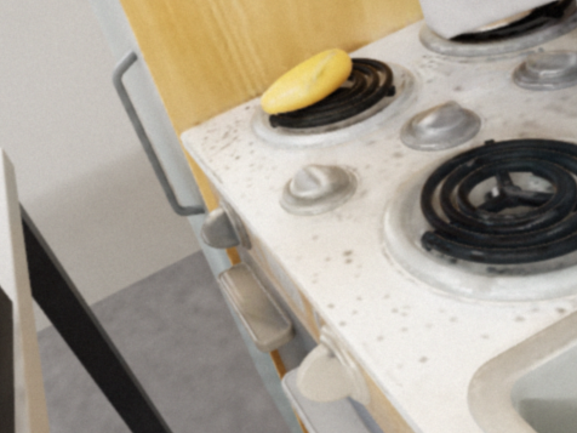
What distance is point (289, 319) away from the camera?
0.474 m

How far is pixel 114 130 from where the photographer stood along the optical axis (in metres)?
1.389

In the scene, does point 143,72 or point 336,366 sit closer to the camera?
point 336,366

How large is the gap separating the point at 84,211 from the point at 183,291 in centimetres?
32.1

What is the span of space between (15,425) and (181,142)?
0.957ft

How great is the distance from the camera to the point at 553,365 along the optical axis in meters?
0.237

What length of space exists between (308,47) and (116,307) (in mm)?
1168

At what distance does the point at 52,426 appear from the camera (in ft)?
4.071

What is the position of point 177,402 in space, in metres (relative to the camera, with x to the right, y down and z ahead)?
(-0.235, 0.393, 1.208)

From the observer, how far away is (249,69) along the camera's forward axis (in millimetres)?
514

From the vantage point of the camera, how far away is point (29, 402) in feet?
0.980

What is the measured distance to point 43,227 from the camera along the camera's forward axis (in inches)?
55.62

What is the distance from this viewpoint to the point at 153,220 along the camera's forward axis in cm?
153.3

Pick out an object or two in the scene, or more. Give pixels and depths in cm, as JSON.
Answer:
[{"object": "yellow banana", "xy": [330, 67], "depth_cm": 43.2}]

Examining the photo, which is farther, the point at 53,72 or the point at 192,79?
the point at 53,72

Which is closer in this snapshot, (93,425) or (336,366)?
(336,366)

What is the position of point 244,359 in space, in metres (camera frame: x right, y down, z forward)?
(-0.097, 0.312, 1.259)

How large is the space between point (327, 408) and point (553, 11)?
13.25 inches
